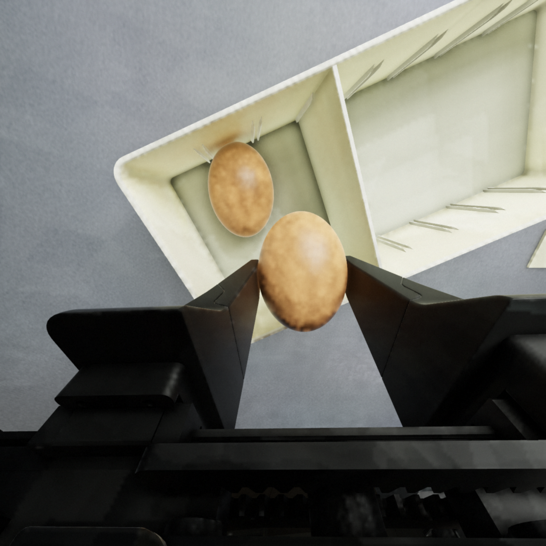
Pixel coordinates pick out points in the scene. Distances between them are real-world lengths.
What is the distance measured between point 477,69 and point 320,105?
144 millimetres

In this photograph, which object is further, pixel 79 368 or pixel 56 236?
pixel 56 236

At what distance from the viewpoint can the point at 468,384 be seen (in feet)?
0.16

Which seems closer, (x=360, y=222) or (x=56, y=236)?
(x=360, y=222)

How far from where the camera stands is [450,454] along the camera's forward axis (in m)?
0.03

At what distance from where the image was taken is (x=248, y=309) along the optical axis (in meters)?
0.08

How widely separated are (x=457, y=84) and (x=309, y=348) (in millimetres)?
256

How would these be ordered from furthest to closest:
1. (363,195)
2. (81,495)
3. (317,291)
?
(363,195)
(317,291)
(81,495)

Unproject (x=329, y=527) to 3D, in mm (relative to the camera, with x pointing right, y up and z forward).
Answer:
(9, -38, 31)

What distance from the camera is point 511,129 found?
0.17 metres

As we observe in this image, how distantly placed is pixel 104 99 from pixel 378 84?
0.612 ft

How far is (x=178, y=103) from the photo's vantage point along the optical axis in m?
0.14

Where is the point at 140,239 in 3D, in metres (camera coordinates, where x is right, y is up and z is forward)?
(-0.108, 0.027, 0.168)

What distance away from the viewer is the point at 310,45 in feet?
0.45

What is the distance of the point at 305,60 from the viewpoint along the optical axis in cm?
13.9

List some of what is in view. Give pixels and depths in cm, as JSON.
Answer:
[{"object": "brown egg", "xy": [315, 252], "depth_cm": 8.2}]

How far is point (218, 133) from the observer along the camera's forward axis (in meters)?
0.11

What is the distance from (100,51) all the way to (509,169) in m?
0.32
